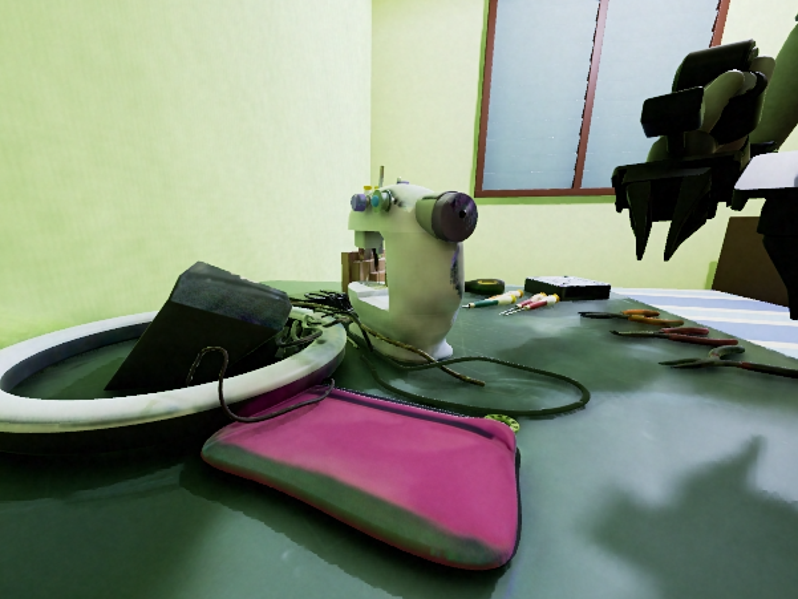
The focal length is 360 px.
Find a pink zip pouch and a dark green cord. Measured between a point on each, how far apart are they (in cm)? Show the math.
Pink zip pouch: pixel (465, 473), depth ~ 16.5 cm
Dark green cord: pixel (518, 413), depth ~ 24.4 cm
Gap in the image plane ~ 6.1 cm
Depth gap = 24.4 - 16.5 = 7.9 cm
Distance = sqrt(gap in the image plane**2 + depth gap**2) = sqrt(6.1**2 + 7.9**2) = 10.0 cm
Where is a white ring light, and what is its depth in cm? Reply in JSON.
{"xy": [130, 419], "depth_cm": 18.8}
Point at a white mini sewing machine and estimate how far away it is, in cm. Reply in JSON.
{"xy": [420, 270], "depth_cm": 31.1}
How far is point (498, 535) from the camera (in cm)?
13.6
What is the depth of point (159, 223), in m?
0.50
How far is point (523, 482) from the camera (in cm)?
18.4
